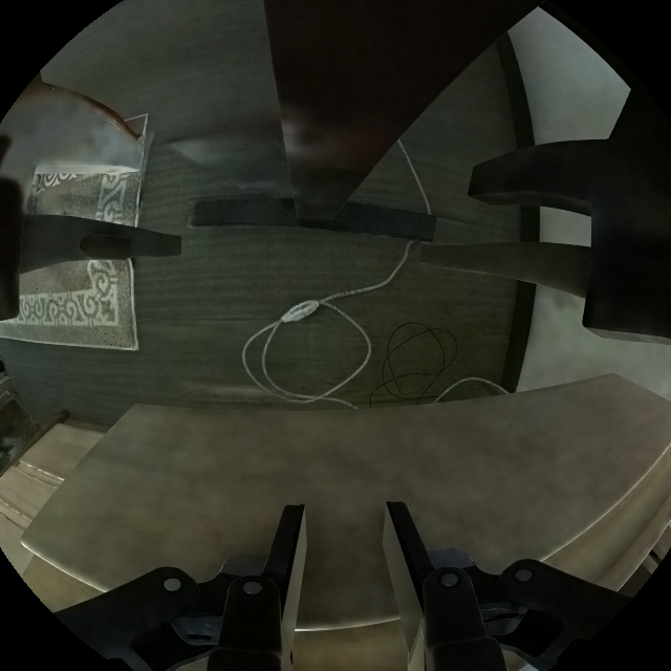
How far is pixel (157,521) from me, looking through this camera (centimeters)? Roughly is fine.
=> 9 cm
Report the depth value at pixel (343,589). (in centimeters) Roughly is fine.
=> 7 cm
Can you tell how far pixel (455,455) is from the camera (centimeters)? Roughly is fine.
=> 15 cm
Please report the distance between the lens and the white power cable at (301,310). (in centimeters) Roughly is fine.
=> 68 cm
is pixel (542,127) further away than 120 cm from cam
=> nope
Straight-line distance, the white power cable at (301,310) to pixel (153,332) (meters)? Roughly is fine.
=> 0.44 m
